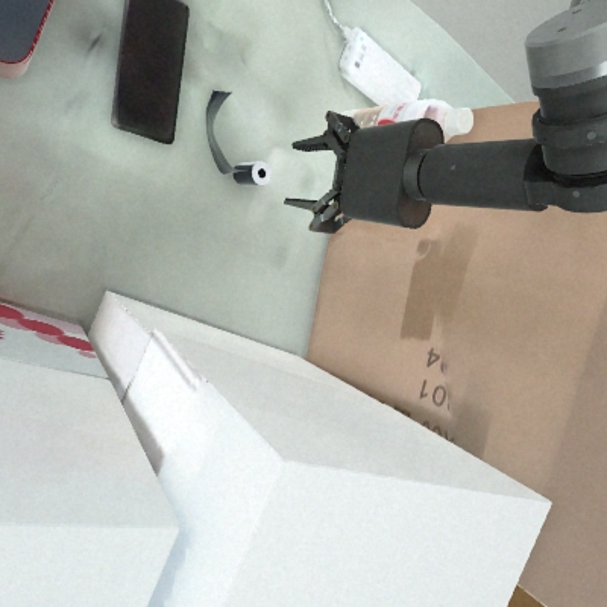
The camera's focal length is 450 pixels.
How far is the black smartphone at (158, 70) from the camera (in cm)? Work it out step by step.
Real size ~ 7.7 cm
Endpoints: (117, 65), (181, 73)
Size in the image = sqrt((181 - 117)**2 + (73 - 65)**2) = 64 px
Distance = focal length * real size / size in the image = 450 * 7.7 / 64 = 54.1 cm
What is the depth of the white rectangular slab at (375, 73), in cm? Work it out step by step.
Real size ~ 7.6 cm
Endpoints: (360, 90), (391, 56)
Size in the image = sqrt((391 - 360)**2 + (90 - 56)**2) = 46 px
Distance = focal length * real size / size in the image = 450 * 7.6 / 46 = 74.3 cm
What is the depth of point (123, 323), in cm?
49.0
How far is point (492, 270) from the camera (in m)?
0.515
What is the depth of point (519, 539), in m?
0.401
